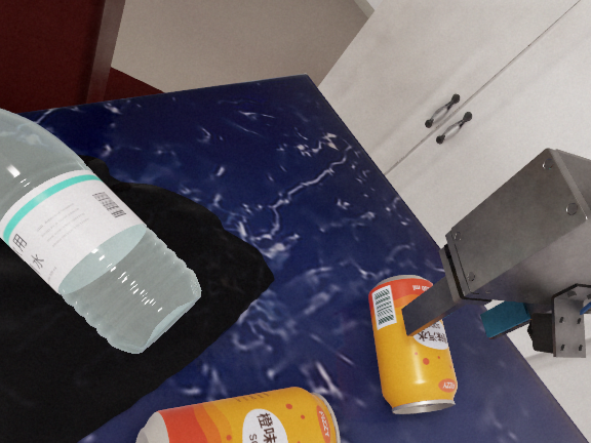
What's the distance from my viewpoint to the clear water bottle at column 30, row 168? I'd say 24.7 cm.
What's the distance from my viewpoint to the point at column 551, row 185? I'd say 18.4 cm.
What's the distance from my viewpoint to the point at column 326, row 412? I'd say 27.5 cm.
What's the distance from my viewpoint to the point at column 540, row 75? I'd say 100.4 cm.
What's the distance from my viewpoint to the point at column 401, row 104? I'd say 129.2 cm.
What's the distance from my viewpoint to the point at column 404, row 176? I'd say 137.3 cm.
